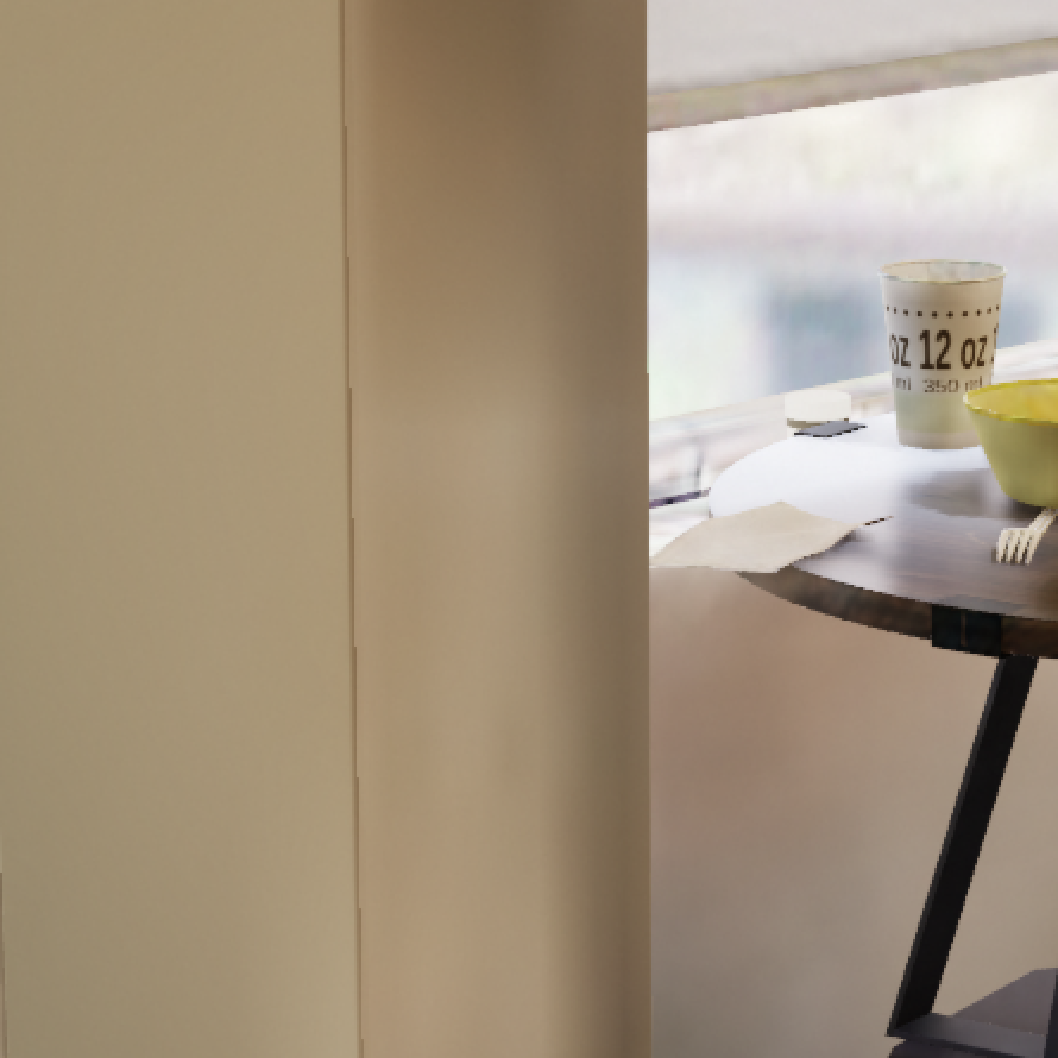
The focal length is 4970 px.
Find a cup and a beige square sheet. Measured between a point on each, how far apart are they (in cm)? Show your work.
Cup: pixel (947, 293), depth ≈ 341.7 cm
Beige square sheet: pixel (719, 545), depth ≈ 316.9 cm
Gap in the image plane ≈ 22.5 cm
Depth gap = 341.7 - 316.9 = 24.8 cm
Straight-line distance = sqrt(gap in the image plane^2 + depth gap^2) = sqrt(22.5^2 + 24.8^2) = 33.5 cm
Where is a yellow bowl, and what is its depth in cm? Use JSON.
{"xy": [1028, 436], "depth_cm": 322.6}
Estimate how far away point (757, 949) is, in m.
4.112
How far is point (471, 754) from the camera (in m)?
1.466
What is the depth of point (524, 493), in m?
1.466
